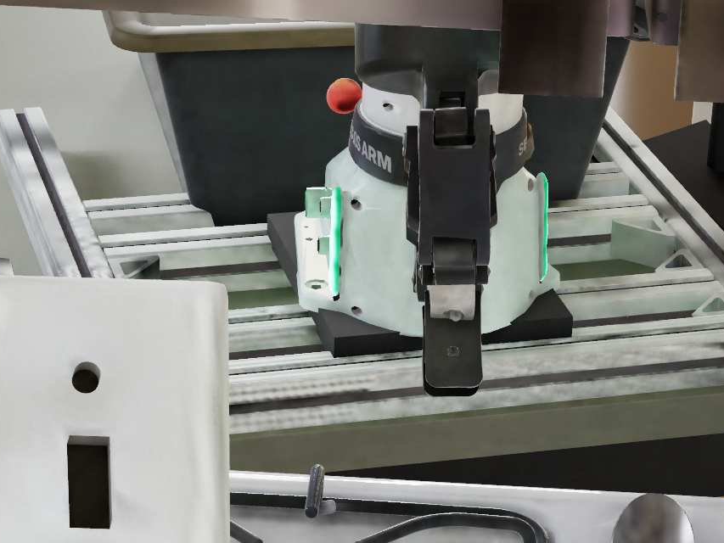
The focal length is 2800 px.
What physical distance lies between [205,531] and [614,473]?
1277 mm

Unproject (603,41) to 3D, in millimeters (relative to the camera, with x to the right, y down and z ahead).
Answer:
(57, -54, 659)

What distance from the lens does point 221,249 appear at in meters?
2.061

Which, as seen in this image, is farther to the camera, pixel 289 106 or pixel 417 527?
pixel 289 106

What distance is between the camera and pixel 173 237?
6.799ft

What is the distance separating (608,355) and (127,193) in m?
0.483

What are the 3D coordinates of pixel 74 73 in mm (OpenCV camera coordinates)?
(-254, -175, 2469)

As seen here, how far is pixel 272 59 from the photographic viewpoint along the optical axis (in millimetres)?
2066

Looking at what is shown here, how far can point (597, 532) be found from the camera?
4.553 feet

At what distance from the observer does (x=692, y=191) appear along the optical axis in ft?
7.361

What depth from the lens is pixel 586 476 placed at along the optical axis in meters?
1.976

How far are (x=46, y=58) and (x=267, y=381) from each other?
712mm

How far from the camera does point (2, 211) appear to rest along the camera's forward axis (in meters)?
2.197

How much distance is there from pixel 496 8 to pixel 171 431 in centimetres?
14.1

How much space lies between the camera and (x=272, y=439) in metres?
1.885

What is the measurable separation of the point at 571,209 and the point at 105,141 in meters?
0.420

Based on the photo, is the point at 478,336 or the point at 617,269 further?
the point at 617,269

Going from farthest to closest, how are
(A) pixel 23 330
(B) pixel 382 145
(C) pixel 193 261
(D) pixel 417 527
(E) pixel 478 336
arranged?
(C) pixel 193 261
(B) pixel 382 145
(D) pixel 417 527
(E) pixel 478 336
(A) pixel 23 330

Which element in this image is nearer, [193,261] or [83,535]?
[83,535]

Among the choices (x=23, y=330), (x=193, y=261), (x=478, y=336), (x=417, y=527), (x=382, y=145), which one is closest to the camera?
(x=23, y=330)

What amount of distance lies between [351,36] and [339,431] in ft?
1.077

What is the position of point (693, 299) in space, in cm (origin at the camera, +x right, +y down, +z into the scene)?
(23.9, 2.0, 202.3)

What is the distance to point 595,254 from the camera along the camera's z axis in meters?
2.146
